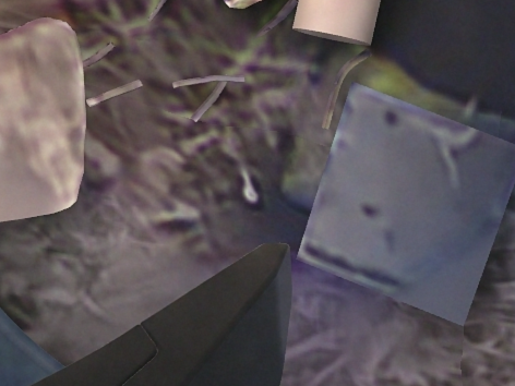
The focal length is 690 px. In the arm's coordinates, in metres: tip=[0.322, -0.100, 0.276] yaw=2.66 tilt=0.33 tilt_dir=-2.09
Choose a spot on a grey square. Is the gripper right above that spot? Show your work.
Grey square: pixel (420, 170)
Going straight down, the gripper lands at: (386, 181)
Offset right in the picture: about 0.017 m
Offset up in the picture: about 0.006 m
Picture right, in the arm's axes = (cos(yaw), sin(yaw)) = (cos(2.66), sin(2.66)) = (-0.886, 0.463)
Picture up, in the arm's axes = (-sin(yaw), cos(yaw)) = (-0.463, -0.886)
Move = offset right * picture right + offset up * picture up = 0.017 * (-0.886, 0.463) + 0.006 * (-0.463, -0.886) = (-0.018, 0.003) m
New position = tip + move = (0.322, -0.100) + (-0.018, 0.003) = (0.304, -0.097) m
Distance to move = sqrt((-0.018)^2 + 0.003^2) = 0.018 m
Lined up (within 0.02 m)? 0.018 < 0.02, so yes
